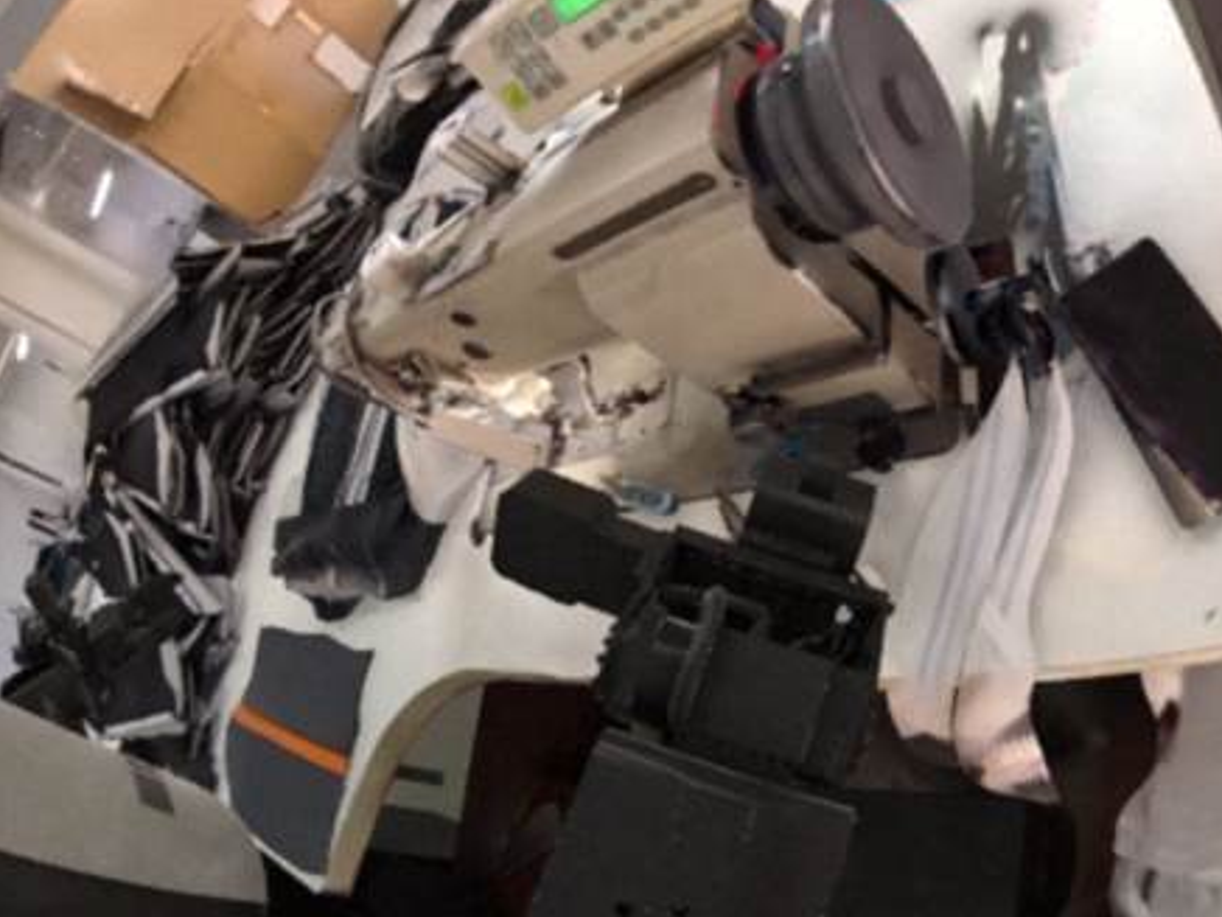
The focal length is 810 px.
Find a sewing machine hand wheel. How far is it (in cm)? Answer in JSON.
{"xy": [831, 133], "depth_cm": 32.4}
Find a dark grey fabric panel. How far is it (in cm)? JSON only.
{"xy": [284, 775], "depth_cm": 86.7}
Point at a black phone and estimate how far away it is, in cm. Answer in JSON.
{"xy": [1214, 399], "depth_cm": 36.6}
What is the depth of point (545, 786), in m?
1.21
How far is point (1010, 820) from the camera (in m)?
0.78
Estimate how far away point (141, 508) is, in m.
1.28
